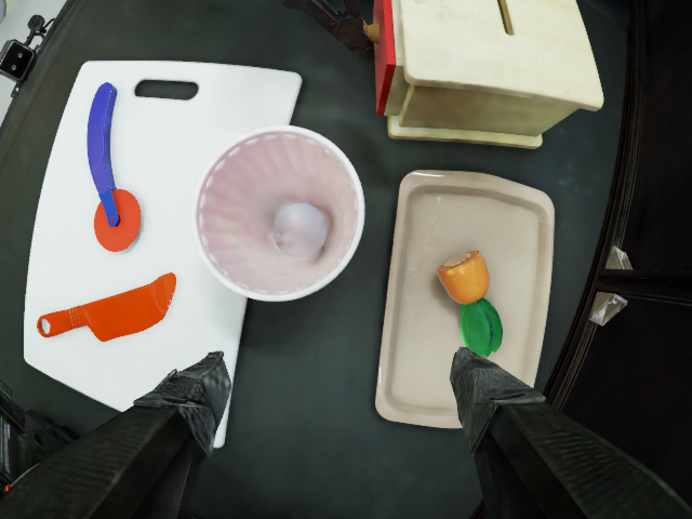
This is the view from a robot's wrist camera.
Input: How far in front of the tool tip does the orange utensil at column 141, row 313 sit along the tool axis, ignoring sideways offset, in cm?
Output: Estimated 15 centimeters.
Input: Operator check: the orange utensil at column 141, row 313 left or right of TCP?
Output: Pretty sure it's left.
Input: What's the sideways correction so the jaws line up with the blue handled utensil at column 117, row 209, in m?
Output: Probably 0.21 meters to the left.
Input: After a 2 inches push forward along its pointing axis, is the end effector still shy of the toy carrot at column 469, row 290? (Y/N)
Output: Y
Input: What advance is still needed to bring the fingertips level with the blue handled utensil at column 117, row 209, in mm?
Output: I'd say 198 millimeters.
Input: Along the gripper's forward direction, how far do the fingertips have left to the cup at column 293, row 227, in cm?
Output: Roughly 20 centimeters.
